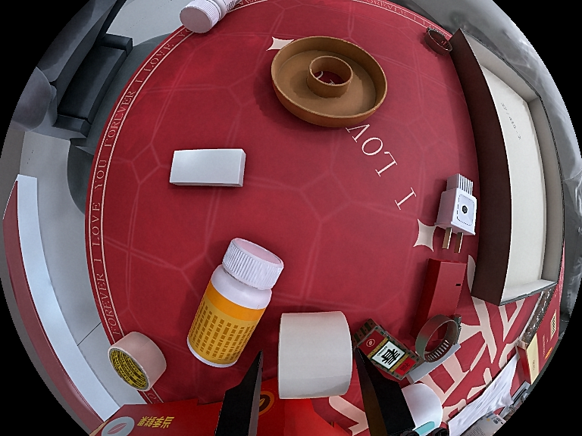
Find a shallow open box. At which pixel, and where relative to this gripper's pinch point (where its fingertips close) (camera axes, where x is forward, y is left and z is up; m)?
[516,191], offset (0.027, -0.243, 0.107)

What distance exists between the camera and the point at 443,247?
117 millimetres

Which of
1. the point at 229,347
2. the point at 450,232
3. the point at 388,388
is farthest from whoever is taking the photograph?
the point at 450,232

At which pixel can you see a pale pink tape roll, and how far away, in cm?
(133, 368), 11.3 cm

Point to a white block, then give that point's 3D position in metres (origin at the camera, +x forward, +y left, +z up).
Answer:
[206, 164], at (0.118, 0.053, 0.034)

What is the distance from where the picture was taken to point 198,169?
118 millimetres

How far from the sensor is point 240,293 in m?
0.092

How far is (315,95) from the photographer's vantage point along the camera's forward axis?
12.9cm

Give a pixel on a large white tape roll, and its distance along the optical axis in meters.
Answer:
[313,349], 0.081 meters

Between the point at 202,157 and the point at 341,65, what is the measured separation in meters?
0.119

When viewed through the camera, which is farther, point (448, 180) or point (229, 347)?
point (448, 180)

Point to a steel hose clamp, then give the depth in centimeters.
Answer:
[421, 336], 10.5 centimeters

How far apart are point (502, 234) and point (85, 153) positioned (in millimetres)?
707

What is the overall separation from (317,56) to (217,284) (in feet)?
0.591

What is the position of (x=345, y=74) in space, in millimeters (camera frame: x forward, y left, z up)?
(123, -41, 107)

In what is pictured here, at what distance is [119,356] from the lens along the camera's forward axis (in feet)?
0.350

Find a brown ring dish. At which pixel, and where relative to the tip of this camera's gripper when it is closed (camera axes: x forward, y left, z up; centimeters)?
[333, 107], offset (2.9, -2.0, 15.5)

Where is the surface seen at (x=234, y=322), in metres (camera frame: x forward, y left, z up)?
(0.091, 0.029, -0.053)

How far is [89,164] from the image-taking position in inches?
11.48

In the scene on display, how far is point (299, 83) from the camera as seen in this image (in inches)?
5.10

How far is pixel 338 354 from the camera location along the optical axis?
79 mm

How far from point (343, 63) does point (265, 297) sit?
162 mm
